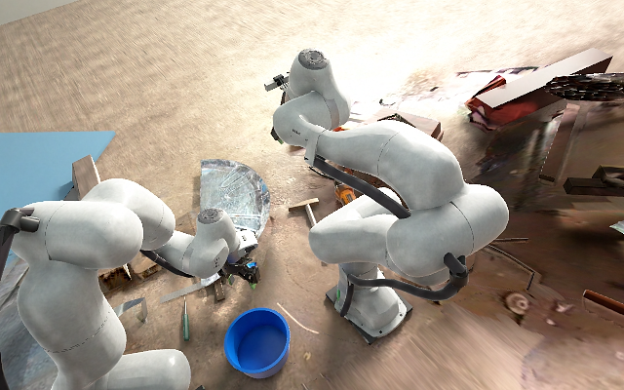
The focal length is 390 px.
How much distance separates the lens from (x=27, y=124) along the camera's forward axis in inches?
83.74

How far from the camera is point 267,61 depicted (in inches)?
91.11

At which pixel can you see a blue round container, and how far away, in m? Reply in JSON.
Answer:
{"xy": [260, 335], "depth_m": 1.150}

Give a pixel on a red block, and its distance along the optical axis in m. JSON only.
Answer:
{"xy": [495, 112], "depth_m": 1.597}

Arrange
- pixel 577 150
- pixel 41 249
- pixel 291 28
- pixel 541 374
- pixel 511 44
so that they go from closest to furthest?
pixel 41 249, pixel 541 374, pixel 577 150, pixel 511 44, pixel 291 28

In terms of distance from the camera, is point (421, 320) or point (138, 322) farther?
point (138, 322)

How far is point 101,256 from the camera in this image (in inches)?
22.90

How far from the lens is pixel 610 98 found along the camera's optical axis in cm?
161.5

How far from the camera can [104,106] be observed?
216.5 centimetres

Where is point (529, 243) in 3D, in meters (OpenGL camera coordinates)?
(0.713, -0.158, -1.269)

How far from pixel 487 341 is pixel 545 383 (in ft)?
0.511

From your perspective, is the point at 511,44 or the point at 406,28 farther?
the point at 406,28

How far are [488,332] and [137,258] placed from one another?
3.764 ft

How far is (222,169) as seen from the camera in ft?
5.351

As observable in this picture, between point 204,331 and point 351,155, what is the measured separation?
790 mm

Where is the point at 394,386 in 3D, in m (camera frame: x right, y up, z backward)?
(0.216, -0.503, -1.019)

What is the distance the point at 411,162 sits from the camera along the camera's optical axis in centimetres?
61.9

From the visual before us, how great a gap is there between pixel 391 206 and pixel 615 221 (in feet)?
3.604

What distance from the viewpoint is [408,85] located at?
197.9 centimetres

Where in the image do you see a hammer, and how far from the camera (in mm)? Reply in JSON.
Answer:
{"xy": [315, 201], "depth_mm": 1470}
